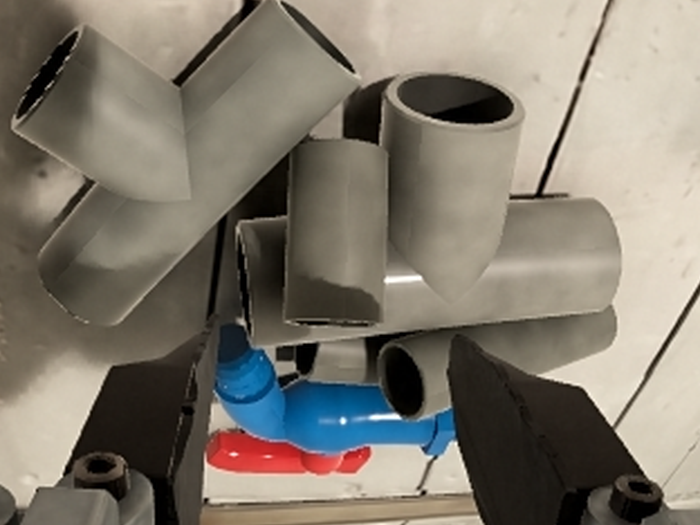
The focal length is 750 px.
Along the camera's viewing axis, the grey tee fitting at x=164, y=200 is 153 millimetres out.
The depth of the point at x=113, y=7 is 151 millimetres.
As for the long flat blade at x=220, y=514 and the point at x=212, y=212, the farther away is the long flat blade at x=220, y=514.
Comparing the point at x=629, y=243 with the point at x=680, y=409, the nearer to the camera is the point at x=629, y=243.
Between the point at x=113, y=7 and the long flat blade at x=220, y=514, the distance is 188 millimetres.
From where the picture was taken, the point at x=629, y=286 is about 241 millimetres away.
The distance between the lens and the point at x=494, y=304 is 186 millimetres.
